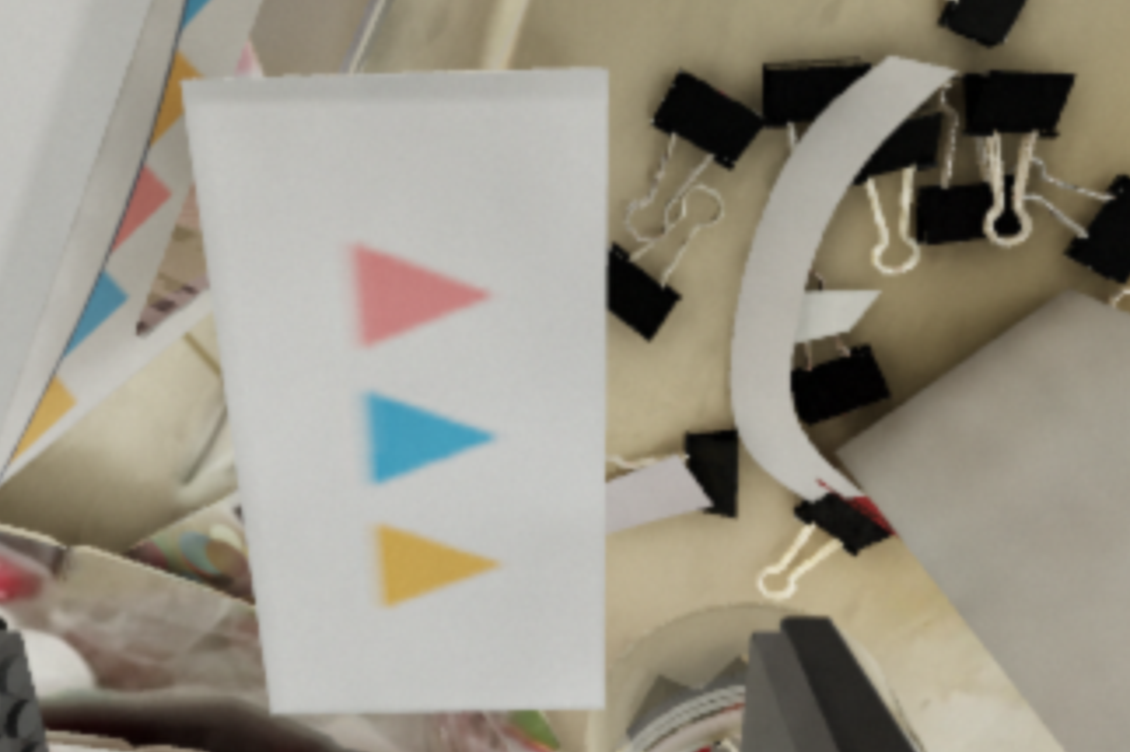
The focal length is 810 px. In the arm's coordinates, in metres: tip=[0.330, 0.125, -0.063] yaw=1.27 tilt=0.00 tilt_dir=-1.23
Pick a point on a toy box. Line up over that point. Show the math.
Toy box: at (362, 480)
Spot straight below the gripper: (430, 567)
Gap right in the image ≈ -0.008 m
Gap up in the image ≈ 0.011 m
Image right, in the arm's axes = (cos(yaw), sin(yaw)) = (cos(1.27), sin(1.27)) = (0.296, 0.955)
Image up, in the arm's axes = (-sin(yaw), cos(yaw)) = (-0.955, 0.296)
Move = gap right × image right + gap up × image up = -0.008 × (0.296, 0.955) + 0.011 × (-0.955, 0.296) = (-0.013, -0.004) m
Target = tip + move = (0.330, 0.125) + (-0.013, -0.004) = (0.317, 0.121) m
Length of the move = √((-0.013)² + (-0.004)²) = 0.014 m
Lined up before moving (within 0.02 m)? 0.014 < 0.02, so yes
